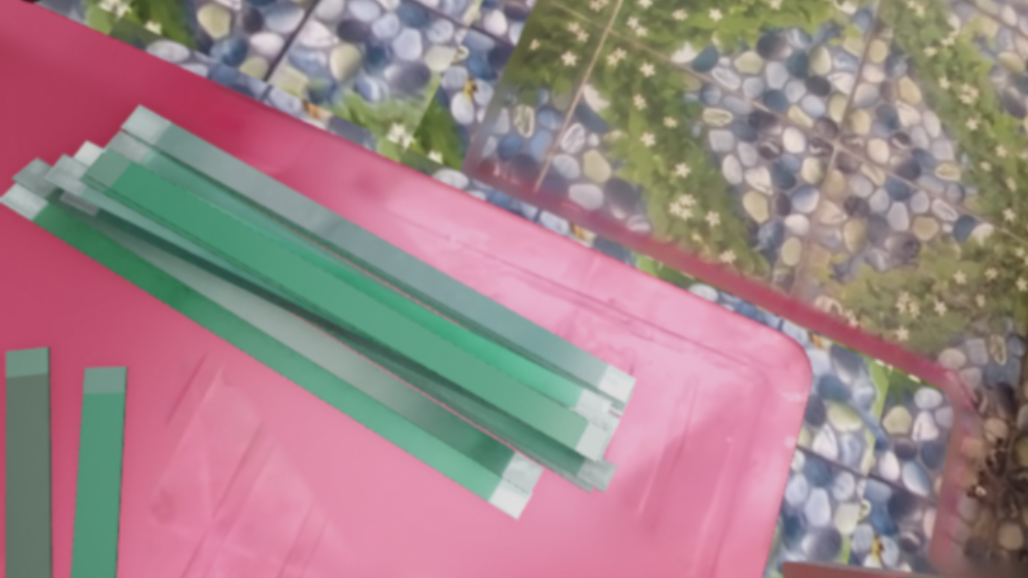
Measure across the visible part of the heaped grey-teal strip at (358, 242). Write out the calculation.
True span ~ 30.8 cm
Edge pixels: (130, 116), (629, 392)
Span in pixels = sqrt((629 - 130)**2 + (392 - 116)**2) = 570 px
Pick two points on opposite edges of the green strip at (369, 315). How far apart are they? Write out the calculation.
True span ~ 29.8 cm
Edge pixels: (97, 161), (602, 448)
Span in pixels = sqrt((602 - 97)**2 + (448 - 161)**2) = 581 px
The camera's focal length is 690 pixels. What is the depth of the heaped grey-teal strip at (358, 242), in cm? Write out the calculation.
Depth = focal length * true span / span in pixels = 690 * 30.8 / 570 = 37.3 cm
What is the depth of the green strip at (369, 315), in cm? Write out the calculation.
Depth = focal length * true span / span in pixels = 690 * 29.8 / 581 = 35.4 cm
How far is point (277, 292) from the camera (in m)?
0.360
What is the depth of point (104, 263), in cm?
35.2
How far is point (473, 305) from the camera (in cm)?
38.8
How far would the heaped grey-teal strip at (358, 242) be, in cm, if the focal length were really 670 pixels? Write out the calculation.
Depth = focal length * true span / span in pixels = 670 * 30.8 / 570 = 36.2 cm
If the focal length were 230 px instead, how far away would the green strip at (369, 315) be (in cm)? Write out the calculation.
Depth = focal length * true span / span in pixels = 230 * 29.8 / 581 = 11.8 cm
